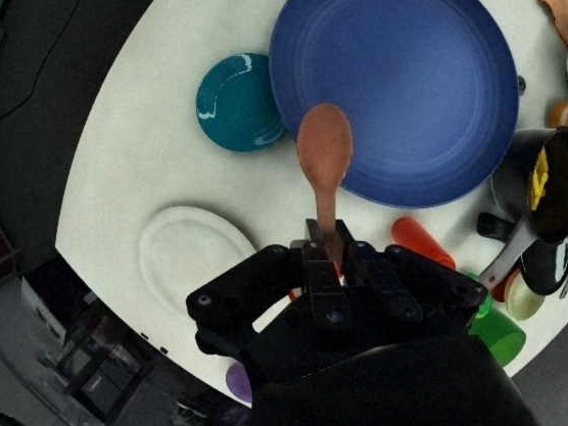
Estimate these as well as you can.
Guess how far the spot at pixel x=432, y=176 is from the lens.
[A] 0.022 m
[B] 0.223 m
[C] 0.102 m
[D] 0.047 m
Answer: B
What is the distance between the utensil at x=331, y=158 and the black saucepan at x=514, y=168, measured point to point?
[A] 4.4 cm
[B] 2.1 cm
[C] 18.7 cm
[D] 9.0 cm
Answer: C
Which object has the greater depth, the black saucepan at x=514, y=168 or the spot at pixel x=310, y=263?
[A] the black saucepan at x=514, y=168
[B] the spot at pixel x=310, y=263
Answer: A
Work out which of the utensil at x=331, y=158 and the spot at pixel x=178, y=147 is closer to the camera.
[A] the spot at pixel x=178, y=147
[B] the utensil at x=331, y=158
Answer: B
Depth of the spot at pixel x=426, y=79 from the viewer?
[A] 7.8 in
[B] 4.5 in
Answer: A
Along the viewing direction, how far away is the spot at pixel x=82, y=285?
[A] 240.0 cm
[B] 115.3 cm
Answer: B
